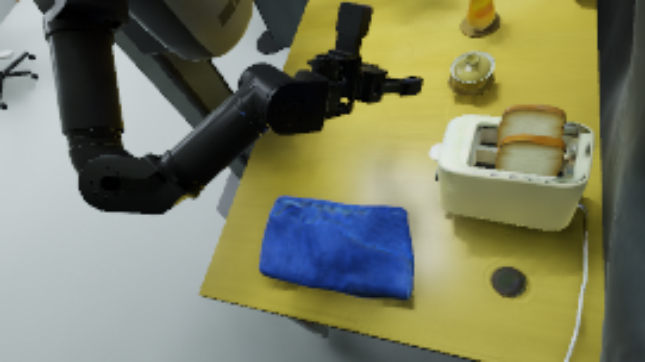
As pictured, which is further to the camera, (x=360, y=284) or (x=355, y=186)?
(x=355, y=186)

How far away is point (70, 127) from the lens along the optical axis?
0.534 metres

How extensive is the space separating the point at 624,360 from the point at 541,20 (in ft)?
2.824

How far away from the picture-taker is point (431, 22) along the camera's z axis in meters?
1.116

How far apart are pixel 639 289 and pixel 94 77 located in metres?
0.706

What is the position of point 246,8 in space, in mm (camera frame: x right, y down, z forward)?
(-168, -360, 843)

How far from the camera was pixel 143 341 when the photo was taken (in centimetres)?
169.1

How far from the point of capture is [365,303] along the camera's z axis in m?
0.765

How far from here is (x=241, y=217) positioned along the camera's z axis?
964 millimetres

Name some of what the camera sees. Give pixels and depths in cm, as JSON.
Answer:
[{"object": "bread slice", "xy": [529, 146], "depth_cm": 61.6}, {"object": "white toaster", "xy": [474, 139], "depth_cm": 71.1}, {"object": "blue towel", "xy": [362, 248], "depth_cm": 76.9}]

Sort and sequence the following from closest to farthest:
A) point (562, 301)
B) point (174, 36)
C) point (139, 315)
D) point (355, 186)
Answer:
point (562, 301), point (174, 36), point (355, 186), point (139, 315)

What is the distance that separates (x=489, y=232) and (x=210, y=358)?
1.295 m

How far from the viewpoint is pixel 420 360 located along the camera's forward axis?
4.412ft

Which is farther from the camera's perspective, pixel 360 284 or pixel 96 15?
pixel 360 284

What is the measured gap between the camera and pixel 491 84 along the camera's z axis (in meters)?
0.925

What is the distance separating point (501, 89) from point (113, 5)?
0.800m

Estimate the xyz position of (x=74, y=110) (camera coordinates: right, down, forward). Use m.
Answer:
(-0.351, -0.096, 0.533)

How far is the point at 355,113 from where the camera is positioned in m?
1.030
